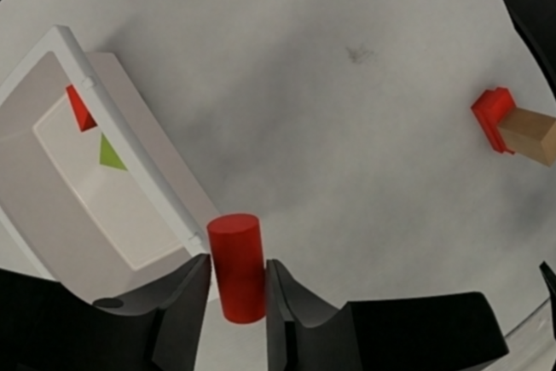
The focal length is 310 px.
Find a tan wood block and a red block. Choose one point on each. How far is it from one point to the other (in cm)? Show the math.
Tan wood block: pixel (544, 147), depth: about 13.7 cm
Red block: pixel (235, 240), depth: about 13.1 cm
Gap in the image plane: about 20.6 cm
Depth gap = 13.7 - 13.1 = 0.6 cm
Distance = sqrt(gap in the image plane^2 + depth gap^2) = sqrt(20.6^2 + 0.6^2) = 20.6 cm
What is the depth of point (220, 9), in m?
0.193
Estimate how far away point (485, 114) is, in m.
0.193
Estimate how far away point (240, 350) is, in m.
0.302
